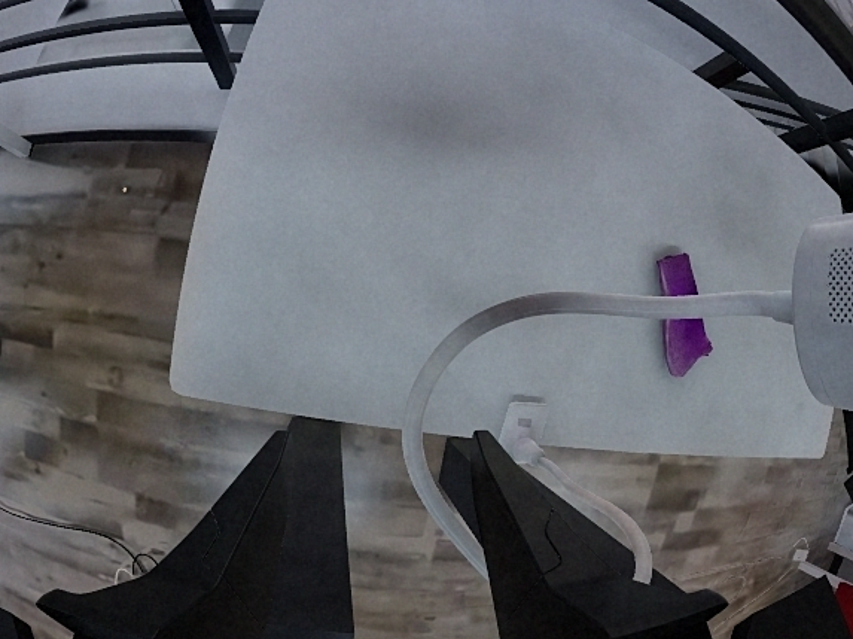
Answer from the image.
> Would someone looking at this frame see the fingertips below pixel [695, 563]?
No.
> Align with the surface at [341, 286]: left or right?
left
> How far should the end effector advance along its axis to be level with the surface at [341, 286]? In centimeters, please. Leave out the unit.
29
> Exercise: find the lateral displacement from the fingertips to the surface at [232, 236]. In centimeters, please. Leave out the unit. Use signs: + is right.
-15
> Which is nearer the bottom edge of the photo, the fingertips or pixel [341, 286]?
The fingertips.
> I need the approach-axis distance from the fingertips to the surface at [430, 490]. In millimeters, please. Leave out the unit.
51
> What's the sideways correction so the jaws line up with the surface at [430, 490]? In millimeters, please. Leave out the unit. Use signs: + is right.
26
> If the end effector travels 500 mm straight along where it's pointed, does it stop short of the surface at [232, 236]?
No.
